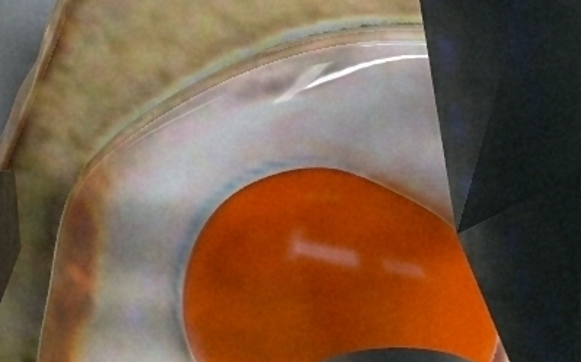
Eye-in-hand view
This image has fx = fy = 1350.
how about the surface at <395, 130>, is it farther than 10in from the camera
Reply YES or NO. NO
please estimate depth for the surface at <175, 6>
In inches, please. approximately 6.2in
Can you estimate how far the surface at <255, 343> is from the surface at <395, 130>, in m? approximately 0.031m
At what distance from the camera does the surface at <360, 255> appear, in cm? approximately 15.9cm
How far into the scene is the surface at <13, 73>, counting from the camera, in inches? approximately 7.4in
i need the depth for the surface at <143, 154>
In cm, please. approximately 16.2cm
